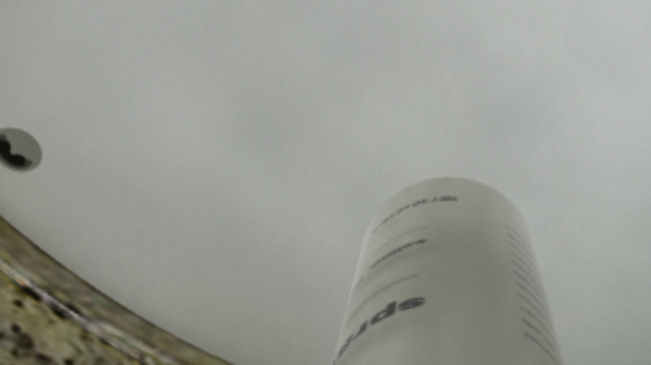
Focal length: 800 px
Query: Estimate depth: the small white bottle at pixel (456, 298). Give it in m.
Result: 0.113 m
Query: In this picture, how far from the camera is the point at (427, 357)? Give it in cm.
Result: 9.9 cm
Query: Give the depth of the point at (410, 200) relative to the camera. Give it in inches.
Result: 6.2 in
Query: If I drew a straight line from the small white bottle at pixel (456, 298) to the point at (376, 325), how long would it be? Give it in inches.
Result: 0.5 in
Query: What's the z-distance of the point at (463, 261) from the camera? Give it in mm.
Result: 125 mm
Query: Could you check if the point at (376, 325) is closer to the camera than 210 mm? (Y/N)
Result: Y
